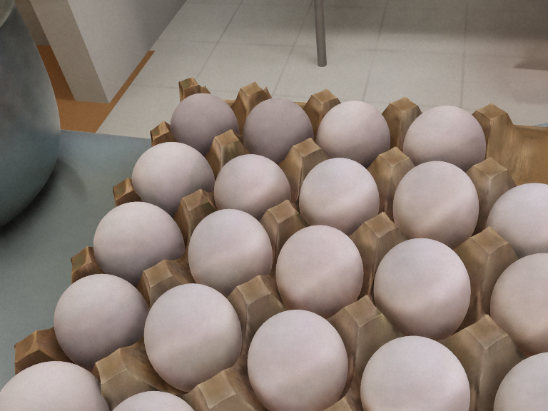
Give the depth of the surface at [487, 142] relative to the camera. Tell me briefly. Estimated at 31.1 centimetres.
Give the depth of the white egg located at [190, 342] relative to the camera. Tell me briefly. Estimated at 22.8 centimetres.
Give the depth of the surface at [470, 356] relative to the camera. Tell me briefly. Estimated at 22.6 centimetres.
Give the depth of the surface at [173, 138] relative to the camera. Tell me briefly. Estimated at 33.4 centimetres.
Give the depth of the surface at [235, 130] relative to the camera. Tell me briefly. Estimated at 34.1 centimetres.
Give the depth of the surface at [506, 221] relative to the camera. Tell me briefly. Estimated at 26.2 centimetres.
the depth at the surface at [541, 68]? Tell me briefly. About 185.3 centimetres from the camera.
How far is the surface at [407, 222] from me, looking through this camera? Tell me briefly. Looks like 27.5 centimetres.
